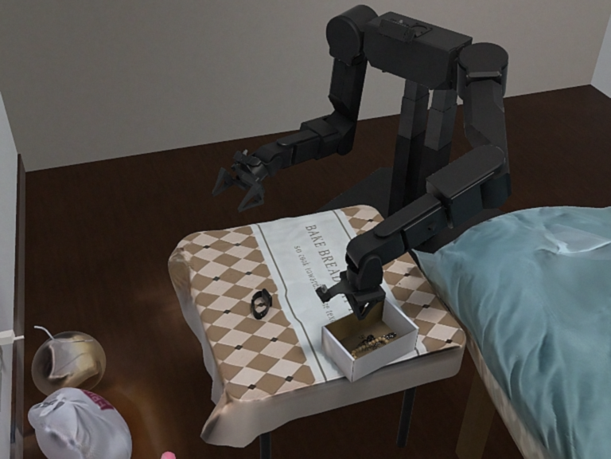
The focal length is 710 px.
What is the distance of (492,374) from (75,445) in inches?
39.94

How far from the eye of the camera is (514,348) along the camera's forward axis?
4.926ft

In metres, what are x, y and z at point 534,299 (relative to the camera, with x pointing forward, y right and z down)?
(1.555, 0.501, 0.152)

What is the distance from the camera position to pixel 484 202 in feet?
4.96

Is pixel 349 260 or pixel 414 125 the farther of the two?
pixel 414 125

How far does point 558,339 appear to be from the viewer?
1.49m

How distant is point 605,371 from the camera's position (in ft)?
4.66

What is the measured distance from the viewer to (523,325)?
59.97 inches

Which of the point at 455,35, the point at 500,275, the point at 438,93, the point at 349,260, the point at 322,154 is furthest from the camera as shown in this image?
the point at 322,154

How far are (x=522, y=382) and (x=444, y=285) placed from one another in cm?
34.8

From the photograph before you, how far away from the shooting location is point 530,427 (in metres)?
1.42

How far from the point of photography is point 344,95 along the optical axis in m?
2.06

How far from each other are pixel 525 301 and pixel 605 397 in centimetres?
26.7

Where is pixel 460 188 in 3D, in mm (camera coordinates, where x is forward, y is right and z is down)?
(1440, 314, -83)

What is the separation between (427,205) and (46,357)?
1186mm

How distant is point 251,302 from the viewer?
171.5 cm

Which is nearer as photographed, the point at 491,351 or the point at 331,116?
the point at 491,351

